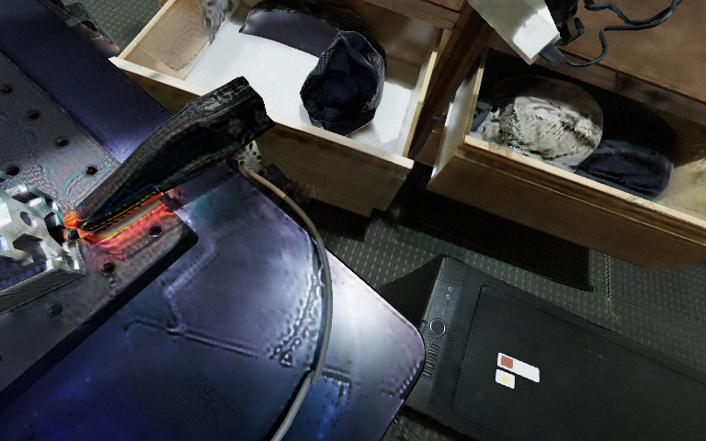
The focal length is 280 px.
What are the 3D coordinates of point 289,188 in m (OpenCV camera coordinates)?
(-0.053, -0.026, 0.234)

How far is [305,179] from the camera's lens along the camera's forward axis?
2.187 feet

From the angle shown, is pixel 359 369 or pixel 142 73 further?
pixel 142 73

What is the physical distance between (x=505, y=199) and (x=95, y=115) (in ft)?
2.29

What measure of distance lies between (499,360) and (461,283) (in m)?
0.12

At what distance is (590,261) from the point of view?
103.6 cm

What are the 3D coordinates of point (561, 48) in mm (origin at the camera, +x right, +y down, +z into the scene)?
(433, -358, 589)

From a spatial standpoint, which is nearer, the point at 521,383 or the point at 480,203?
the point at 521,383

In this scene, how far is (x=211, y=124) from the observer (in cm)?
13.7

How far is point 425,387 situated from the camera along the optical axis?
40.4 cm

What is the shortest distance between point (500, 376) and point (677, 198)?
70.8 centimetres

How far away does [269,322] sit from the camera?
5.86 inches

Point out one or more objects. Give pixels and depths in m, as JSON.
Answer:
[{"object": "dark navy cloth", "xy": [346, 106], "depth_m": 0.668}]

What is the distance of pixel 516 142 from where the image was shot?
0.72 metres

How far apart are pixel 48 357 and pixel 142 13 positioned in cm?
158.3

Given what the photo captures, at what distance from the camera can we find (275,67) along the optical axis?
0.78 m

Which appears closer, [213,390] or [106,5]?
[213,390]

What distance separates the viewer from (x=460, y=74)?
71.2cm
